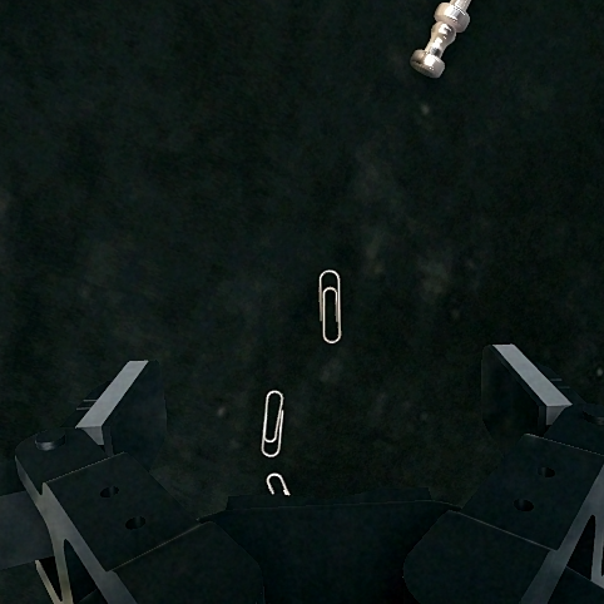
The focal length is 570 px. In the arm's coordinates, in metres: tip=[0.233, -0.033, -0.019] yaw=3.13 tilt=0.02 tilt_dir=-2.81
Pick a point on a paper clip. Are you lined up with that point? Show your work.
Paper clip: at (321, 296)
Spot straight below the gripper: (316, 308)
Offset right in the image: about 0.002 m
Offset up in the image: about 0.006 m
Image right, in the arm's axes = (cos(yaw), sin(yaw)) = (cos(3.13), sin(3.13)) = (-1.000, 0.012)
Image up, in the arm's axes = (-sin(yaw), cos(yaw)) = (-0.012, -1.000)
Move = offset right * image right + offset up * image up = 0.002 * (-1.000, 0.012) + 0.006 * (-0.012, -1.000) = (-0.002, -0.006) m
Goal = tip + move = (0.233, -0.033) + (-0.002, -0.006) = (0.231, -0.039) m
Length of the move = sqrt((-0.002)^2 + (-0.006)^2) = 0.006 m
Lined up (within 0.02 m)? 0.006 < 0.02, so yes
